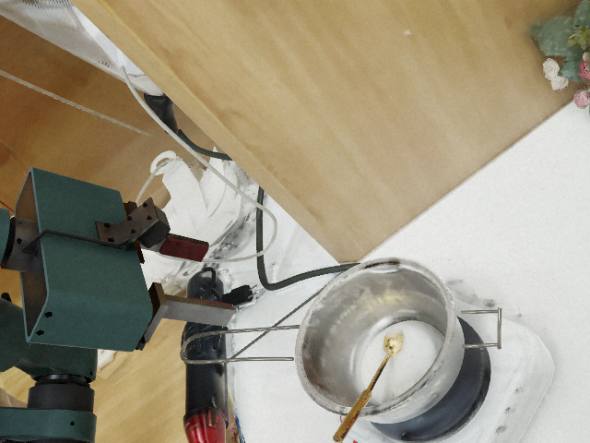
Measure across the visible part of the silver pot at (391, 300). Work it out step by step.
Physical size ~ 10.8 cm
Opposite edges: (322, 290), (379, 423)
Apparent size = sqrt((379 - 322)**2 + (423 - 290)**2) = 145 px
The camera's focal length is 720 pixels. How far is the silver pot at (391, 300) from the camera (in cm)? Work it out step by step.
Depth = focal length * physical size / apparent size = 720 * 10.8 / 145 = 53.6 cm
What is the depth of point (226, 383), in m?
0.713
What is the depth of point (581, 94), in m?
0.599
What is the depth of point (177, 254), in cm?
61.0
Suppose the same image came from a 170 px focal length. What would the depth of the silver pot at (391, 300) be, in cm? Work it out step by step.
Depth = focal length * physical size / apparent size = 170 * 10.8 / 145 = 12.7 cm
